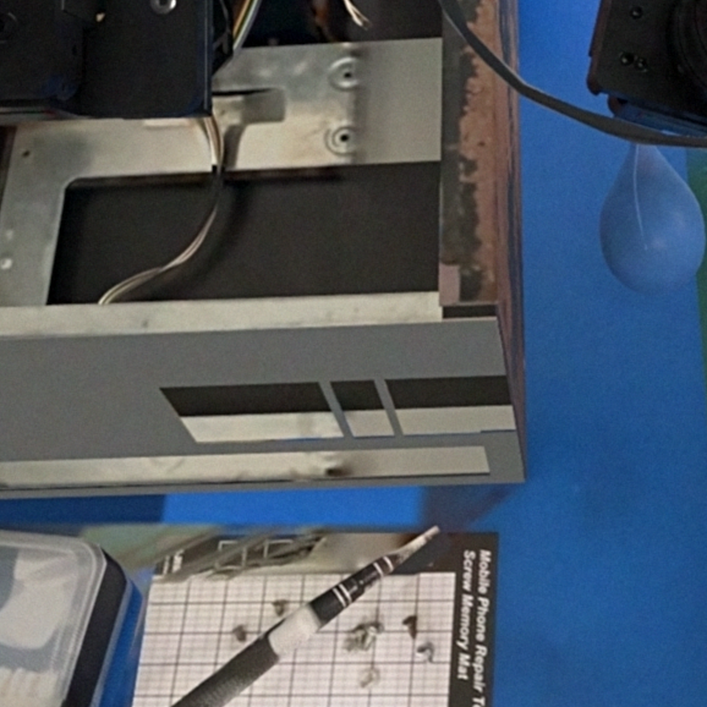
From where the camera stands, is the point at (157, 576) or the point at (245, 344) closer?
The point at (245, 344), by the look of it.
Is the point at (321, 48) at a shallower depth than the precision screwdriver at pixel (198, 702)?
Nope.
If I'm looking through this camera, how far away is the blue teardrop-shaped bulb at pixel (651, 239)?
That's 59.0 centimeters.
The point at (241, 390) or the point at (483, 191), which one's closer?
The closer one is the point at (483, 191).
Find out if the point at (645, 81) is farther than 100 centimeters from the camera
Nope.
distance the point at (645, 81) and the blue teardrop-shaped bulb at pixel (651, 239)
Straight line: 9.0 centimeters.
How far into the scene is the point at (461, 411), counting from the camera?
Maybe 62.3 centimeters.
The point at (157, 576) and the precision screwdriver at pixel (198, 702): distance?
roughly 6.4 centimeters
